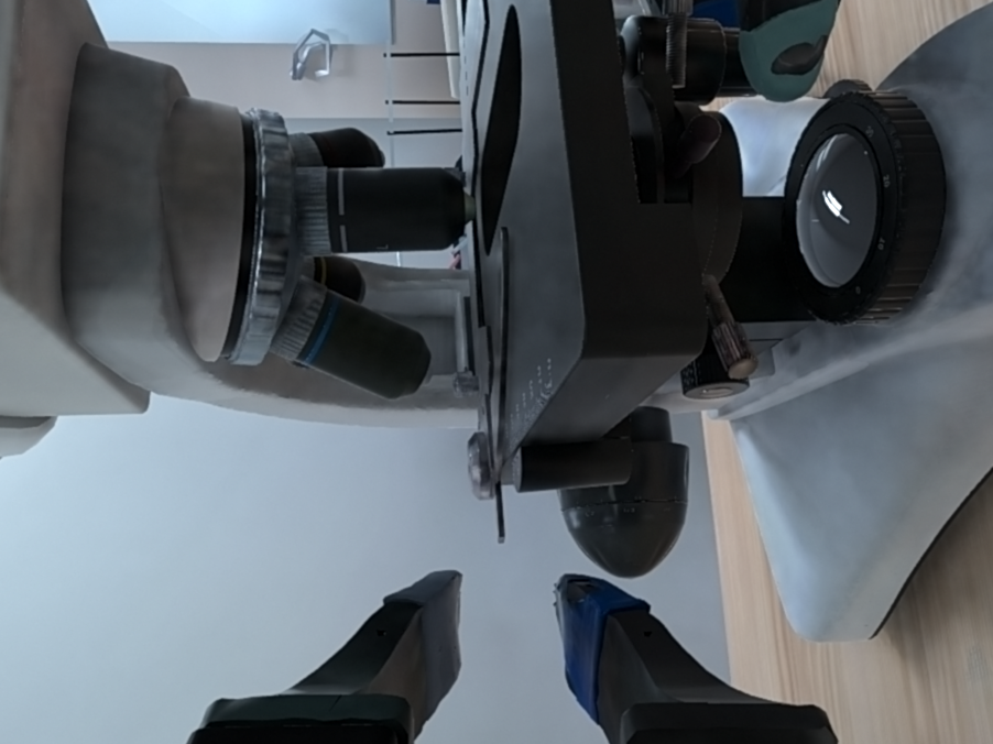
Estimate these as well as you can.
alignment move for the point at [257, 234]? Jog 0.060 meters left and 0.084 meters up.
Operator question: is the point at [395, 215] to the gripper's left in this view? Yes.
Please tell me the depth of the point at [257, 234] as seen from the camera. Estimated at 0.191 meters.
What's the image-vertical offset of the point at [395, 215] from the gripper's line in the wrist camera? That's 0.087 meters up, gripper frame.
Determine the axial distance between the fingertips and the point at [395, 215]. 0.029 meters along the approach axis.
